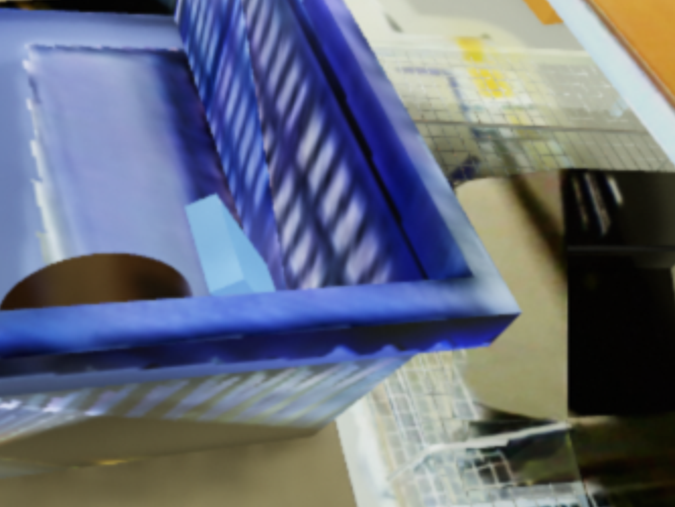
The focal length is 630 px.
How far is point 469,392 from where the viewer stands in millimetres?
868

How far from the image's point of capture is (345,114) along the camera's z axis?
28.3cm

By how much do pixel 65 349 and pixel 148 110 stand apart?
1.046 feet

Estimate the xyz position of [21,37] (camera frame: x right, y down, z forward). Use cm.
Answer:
(-23.1, -15.8, 44.7)

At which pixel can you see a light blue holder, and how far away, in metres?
(221, 254), 0.207 metres

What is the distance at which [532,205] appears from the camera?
1105mm

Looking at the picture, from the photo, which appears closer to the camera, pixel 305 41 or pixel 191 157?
pixel 305 41

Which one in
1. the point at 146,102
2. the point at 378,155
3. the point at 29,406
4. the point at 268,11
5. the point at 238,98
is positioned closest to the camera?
the point at 29,406

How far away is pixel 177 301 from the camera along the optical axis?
0.17 m

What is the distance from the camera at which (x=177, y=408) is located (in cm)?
23.0

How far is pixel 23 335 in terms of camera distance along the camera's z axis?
14.8cm

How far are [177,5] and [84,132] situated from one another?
0.525 feet

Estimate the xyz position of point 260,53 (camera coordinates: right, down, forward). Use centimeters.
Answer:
(-4.5, -10.9, 36.4)

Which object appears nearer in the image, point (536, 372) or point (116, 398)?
point (116, 398)

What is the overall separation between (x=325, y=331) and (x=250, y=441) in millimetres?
141

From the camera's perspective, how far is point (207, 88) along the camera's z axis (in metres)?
0.45

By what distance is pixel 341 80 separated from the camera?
11.28 inches

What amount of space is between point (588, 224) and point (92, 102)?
108.8cm
